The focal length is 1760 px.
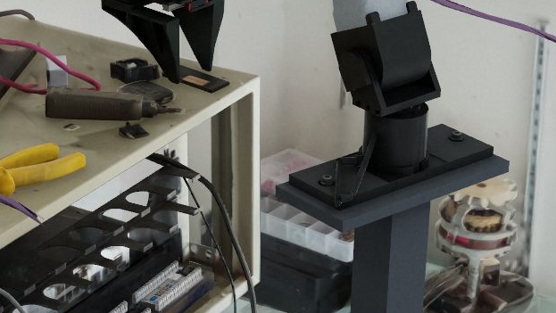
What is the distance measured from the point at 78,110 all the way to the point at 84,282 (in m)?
0.181

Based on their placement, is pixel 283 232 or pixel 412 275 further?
pixel 283 232

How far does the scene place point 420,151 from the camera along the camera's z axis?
1706mm

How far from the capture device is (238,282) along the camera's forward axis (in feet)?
6.712

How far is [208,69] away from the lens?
1.973 meters

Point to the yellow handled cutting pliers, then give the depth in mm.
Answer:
(26, 168), 1686 mm

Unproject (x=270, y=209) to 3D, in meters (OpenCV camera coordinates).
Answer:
(-0.011, 0.080, 2.683)

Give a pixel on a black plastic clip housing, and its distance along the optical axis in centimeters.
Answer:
(127, 74), 193.3 centimeters

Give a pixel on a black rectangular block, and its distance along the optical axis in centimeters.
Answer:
(192,78), 195.2 centimeters

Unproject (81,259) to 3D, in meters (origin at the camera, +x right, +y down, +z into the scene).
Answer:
(-0.211, 0.111, 1.892)

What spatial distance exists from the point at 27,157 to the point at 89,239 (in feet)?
0.657

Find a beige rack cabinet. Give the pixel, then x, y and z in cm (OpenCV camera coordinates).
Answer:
(238,190), at (-4.5, 3.9, 203.0)

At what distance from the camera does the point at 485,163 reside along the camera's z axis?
175.5cm

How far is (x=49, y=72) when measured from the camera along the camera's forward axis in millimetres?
1903

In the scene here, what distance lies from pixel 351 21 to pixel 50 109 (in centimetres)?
36.1

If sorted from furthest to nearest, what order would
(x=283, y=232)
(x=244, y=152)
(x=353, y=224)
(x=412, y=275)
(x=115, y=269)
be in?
(x=283, y=232) > (x=244, y=152) > (x=115, y=269) > (x=412, y=275) > (x=353, y=224)

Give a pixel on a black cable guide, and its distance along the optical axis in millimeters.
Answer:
(119, 239), 1937 millimeters

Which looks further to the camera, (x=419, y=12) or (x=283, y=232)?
(x=283, y=232)

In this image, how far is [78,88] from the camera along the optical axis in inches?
73.22

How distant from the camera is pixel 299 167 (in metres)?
2.750

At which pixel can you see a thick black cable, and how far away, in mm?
(244,265), 2042 mm

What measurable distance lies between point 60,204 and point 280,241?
1017 mm

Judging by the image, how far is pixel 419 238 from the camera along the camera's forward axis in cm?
174.6
